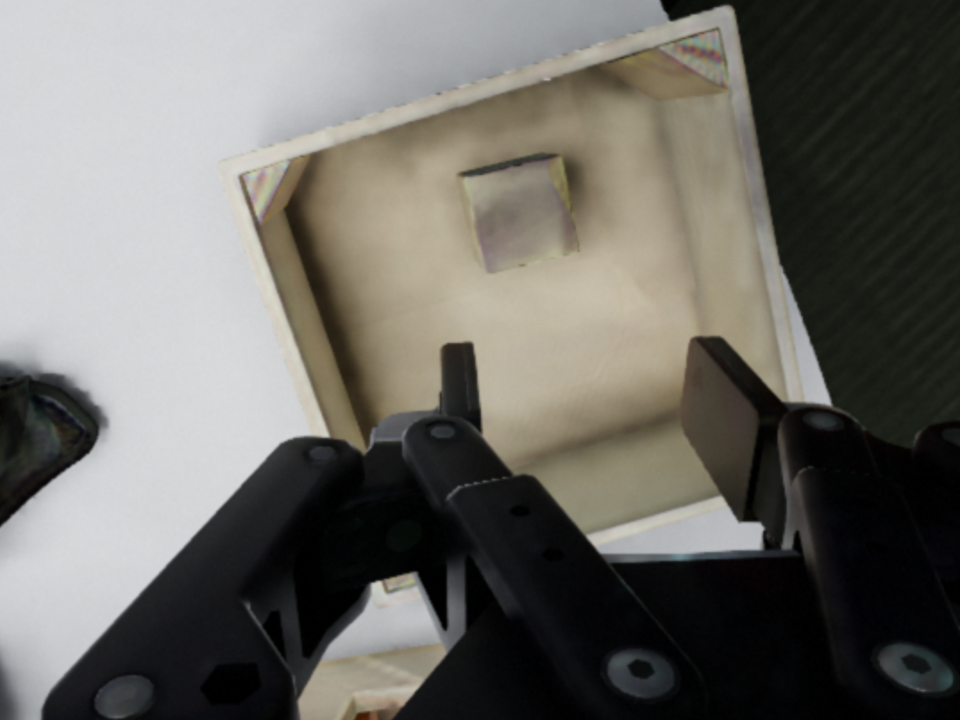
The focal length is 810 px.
I'm wondering whether the block at (x=530, y=195) is less wide than 6 centimetres. Reply YES or NO.
YES.
What's the range from the camera to the block at (x=530, y=195)? Use cm.
Maybe 23.2 centimetres.
